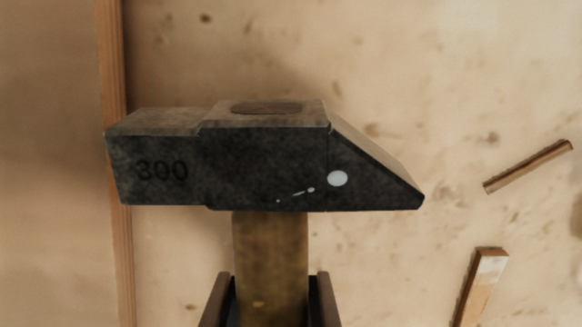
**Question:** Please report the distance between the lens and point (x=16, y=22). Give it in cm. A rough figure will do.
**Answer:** 10 cm, roughly.

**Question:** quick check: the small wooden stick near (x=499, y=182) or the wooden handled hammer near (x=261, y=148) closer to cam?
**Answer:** The wooden handled hammer is closest.

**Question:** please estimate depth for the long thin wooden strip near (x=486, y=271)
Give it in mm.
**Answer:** The depth is 156 mm.

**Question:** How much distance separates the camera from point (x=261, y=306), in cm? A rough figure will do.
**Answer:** 10 cm, roughly.

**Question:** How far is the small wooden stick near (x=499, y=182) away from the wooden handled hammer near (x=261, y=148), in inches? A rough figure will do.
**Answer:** That's roughly 5 in.

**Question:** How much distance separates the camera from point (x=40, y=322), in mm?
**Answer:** Roughly 151 mm from the viewpoint.

